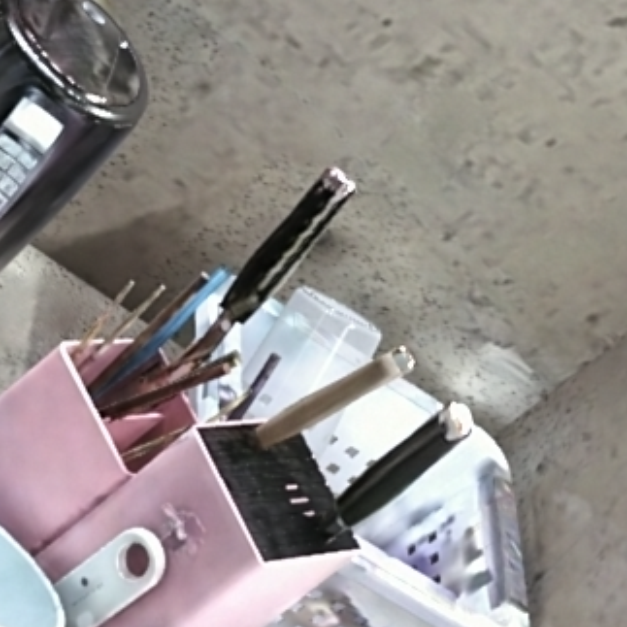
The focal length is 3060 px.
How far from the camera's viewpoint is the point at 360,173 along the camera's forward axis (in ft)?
7.174

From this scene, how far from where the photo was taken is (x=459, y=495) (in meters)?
2.262

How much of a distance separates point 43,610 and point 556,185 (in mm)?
556

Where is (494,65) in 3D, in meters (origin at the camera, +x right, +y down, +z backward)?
(0.125, -0.172, -2.122)

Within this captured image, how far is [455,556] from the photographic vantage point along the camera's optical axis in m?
2.227

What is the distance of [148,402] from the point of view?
6.138ft

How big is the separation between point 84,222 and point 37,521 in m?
0.382

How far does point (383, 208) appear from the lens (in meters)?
2.207

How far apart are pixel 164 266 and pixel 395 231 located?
0.566 ft

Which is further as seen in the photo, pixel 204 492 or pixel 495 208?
pixel 495 208

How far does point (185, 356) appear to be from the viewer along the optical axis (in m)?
1.942

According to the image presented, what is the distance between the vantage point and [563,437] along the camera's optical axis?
2274 mm

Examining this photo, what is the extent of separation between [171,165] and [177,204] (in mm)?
36

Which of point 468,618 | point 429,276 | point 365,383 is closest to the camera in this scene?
point 365,383

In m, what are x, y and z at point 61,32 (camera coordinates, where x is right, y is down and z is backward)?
(-0.160, -0.179, -1.938)

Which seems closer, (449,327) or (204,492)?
(204,492)

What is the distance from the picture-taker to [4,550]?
1.872m

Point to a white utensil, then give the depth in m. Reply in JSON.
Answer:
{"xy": [117, 583], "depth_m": 1.837}
